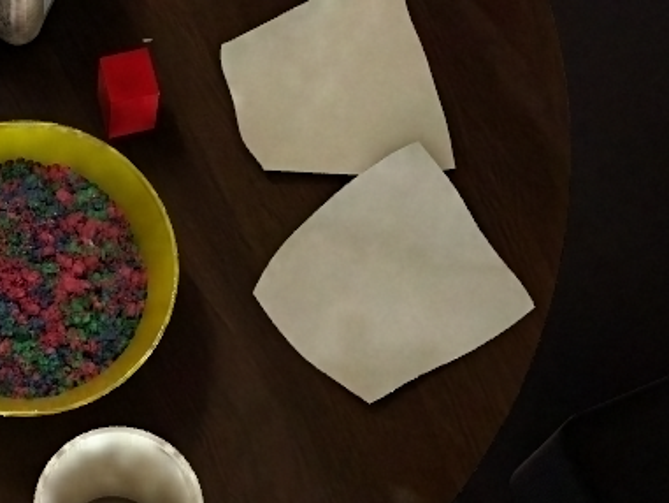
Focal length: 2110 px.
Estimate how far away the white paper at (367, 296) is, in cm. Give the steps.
Physical size ~ 13.2 cm
Opposite edges: (295, 347), (475, 222)
Size in pixels = sqrt((475 - 295)**2 + (347 - 222)**2) = 219 px
Depth = focal length * physical size / size in pixels = 2110 * 13.2 / 219 = 127.2 cm
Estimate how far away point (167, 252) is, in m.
1.204
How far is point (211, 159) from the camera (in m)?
1.281
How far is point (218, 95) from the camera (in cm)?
129.2
